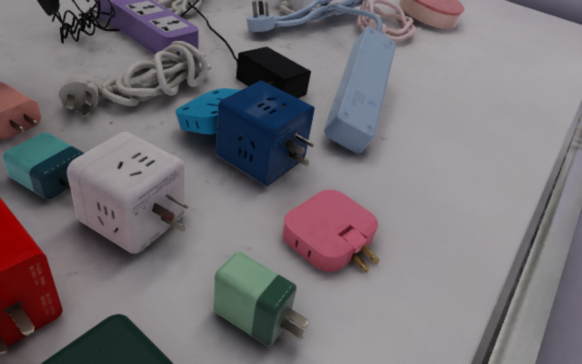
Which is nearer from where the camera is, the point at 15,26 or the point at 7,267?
the point at 7,267

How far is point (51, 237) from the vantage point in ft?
1.098

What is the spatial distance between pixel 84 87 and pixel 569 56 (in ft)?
2.311

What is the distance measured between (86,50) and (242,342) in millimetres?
412

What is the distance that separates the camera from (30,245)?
0.254 metres

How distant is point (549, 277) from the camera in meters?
0.391

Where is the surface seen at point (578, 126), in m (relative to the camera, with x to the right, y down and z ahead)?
(0.363, -0.069, 0.595)

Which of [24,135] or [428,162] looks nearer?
[24,135]

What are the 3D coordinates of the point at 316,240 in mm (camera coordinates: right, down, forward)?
(18, 43, 344)

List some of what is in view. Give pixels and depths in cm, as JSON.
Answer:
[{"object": "dark blue plug adapter", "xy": [267, 127], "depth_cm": 37.1}, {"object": "light green plug adapter", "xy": [255, 308], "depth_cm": 27.5}, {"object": "white plug adapter", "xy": [136, 173], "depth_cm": 31.3}, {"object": "pink plug adapter", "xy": [329, 236], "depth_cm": 34.9}, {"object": "light blue power strip", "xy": [362, 92], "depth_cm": 47.2}]

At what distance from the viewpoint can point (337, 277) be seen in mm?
343

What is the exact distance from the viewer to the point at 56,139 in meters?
0.376

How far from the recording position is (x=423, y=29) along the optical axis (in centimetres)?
74.1

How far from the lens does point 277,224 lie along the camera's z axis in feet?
1.231

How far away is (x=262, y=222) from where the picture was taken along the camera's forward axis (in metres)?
0.374

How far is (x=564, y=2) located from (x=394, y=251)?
779 millimetres

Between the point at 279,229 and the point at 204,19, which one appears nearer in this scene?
the point at 279,229

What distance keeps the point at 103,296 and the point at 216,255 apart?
0.080 m
